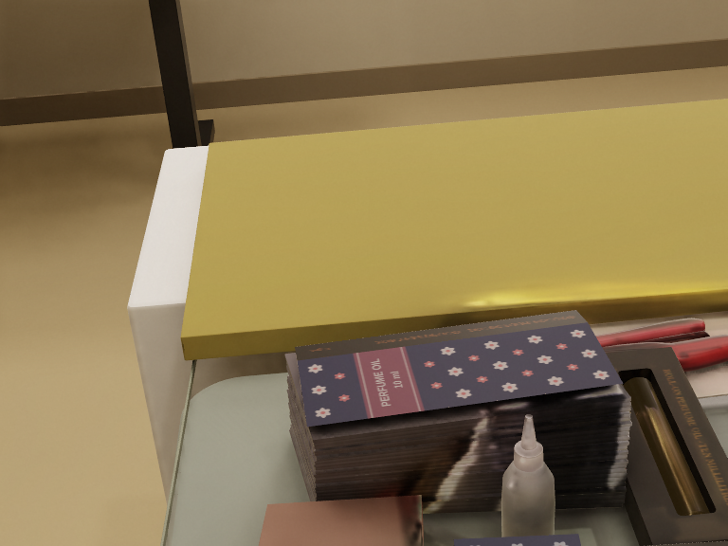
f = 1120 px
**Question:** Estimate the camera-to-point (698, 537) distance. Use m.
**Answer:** 0.564 m.

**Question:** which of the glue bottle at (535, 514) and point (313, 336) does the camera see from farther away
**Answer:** Point (313, 336).

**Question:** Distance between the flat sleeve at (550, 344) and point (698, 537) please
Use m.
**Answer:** 0.125 m.

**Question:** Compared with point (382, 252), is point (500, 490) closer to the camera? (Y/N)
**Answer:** Y.

